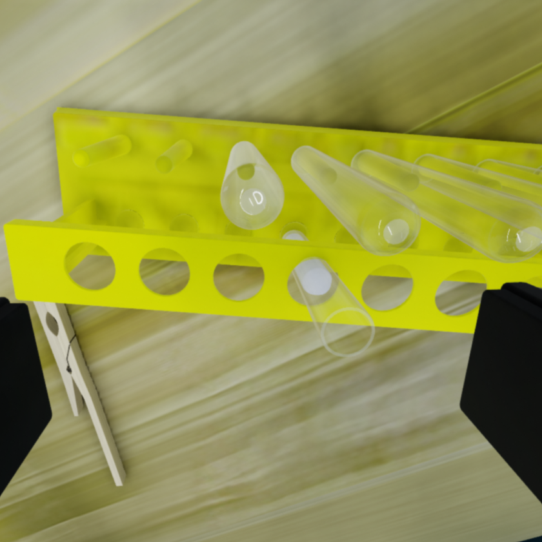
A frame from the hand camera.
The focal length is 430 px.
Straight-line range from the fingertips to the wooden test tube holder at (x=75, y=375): 257 millimeters.
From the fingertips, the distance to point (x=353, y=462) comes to 311 millimeters.
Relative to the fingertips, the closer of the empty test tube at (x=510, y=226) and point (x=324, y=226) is the empty test tube at (x=510, y=226).
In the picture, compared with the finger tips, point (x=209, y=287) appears higher.
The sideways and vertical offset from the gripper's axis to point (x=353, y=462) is 95 millimeters to the right and 203 millimeters down.
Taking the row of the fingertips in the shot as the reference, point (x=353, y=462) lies below it.
